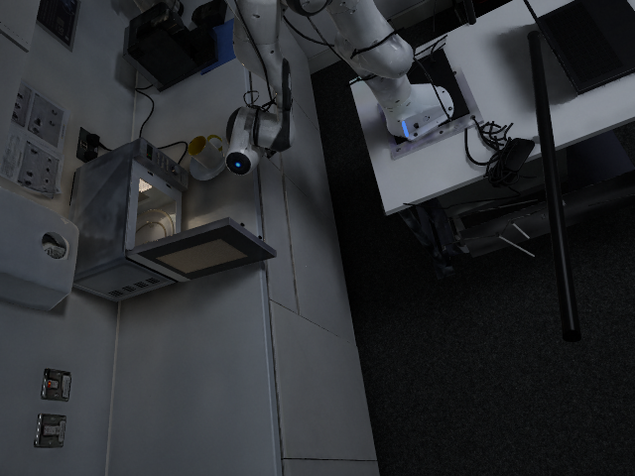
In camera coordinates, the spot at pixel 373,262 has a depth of 232 cm.
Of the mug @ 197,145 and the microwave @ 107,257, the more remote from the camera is the mug.
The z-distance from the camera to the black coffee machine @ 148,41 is 186 cm.
